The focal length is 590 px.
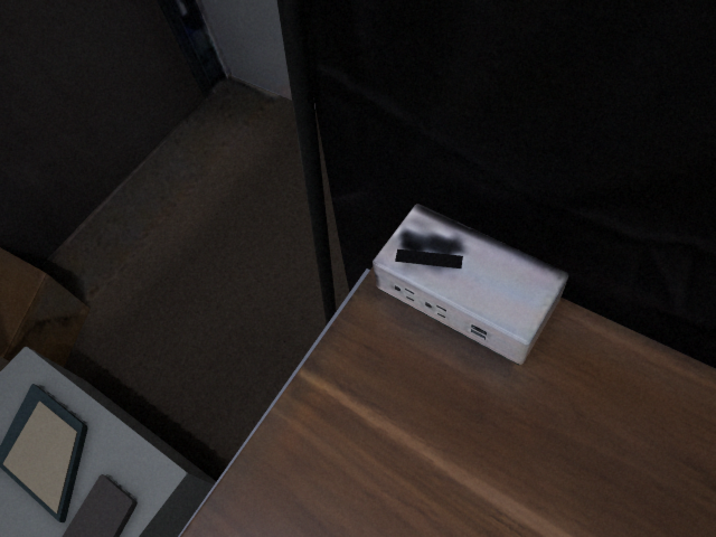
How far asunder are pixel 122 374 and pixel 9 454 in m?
0.372

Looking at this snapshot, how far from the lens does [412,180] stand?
23.72 inches

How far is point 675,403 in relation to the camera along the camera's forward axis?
0.444m

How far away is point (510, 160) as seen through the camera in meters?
0.472

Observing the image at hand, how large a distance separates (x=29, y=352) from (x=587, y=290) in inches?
46.53

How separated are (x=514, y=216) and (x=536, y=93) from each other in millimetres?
143

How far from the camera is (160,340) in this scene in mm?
1516

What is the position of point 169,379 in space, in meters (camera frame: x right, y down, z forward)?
(-0.469, 0.277, 1.460)

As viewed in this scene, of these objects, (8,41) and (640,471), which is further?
(8,41)

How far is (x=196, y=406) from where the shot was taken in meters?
1.416

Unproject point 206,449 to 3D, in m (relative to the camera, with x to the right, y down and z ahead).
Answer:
(-0.352, 0.420, 1.363)

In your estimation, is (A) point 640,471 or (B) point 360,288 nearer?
(A) point 640,471

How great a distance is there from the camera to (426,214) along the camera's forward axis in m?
0.501

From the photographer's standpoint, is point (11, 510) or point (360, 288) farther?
point (11, 510)

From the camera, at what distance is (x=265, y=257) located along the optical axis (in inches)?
62.80

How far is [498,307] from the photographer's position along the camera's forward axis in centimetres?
44.9

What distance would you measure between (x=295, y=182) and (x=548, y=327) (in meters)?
1.300
